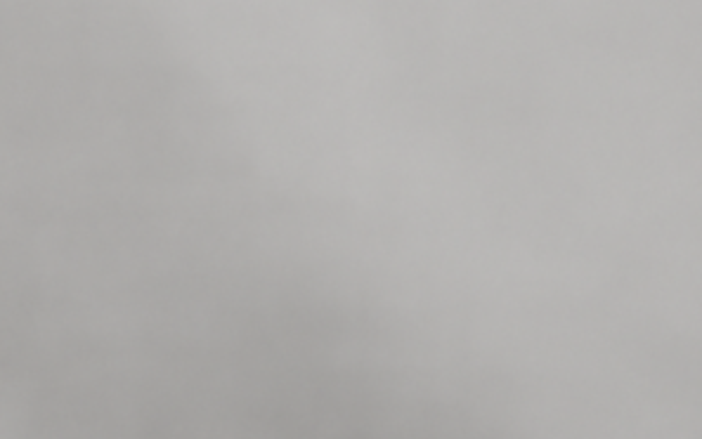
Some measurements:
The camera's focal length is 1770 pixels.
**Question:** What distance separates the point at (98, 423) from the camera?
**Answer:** 0.223 meters.

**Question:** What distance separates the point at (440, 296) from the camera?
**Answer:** 0.219 meters.

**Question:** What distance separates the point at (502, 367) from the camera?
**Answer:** 0.221 meters.

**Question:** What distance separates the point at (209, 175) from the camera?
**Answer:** 0.214 meters.

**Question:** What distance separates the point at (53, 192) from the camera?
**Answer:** 0.214 meters.

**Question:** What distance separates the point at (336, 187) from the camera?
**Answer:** 0.215 meters.

